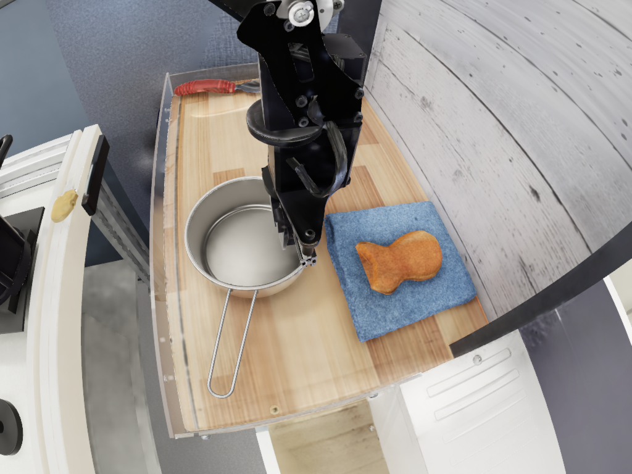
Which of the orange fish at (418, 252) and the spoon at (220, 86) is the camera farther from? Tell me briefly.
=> The spoon, it's more distant.
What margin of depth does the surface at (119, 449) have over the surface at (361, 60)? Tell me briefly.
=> The gap is 212 millimeters.
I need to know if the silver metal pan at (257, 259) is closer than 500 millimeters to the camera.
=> Yep.
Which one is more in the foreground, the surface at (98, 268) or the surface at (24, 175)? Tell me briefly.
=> Pretty sure it's the surface at (24, 175).
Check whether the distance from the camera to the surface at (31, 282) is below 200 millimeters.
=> Nope.
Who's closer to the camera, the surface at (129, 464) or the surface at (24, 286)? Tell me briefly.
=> Going with the surface at (24, 286).
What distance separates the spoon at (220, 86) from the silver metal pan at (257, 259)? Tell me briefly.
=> Somewhere around 248 millimeters.
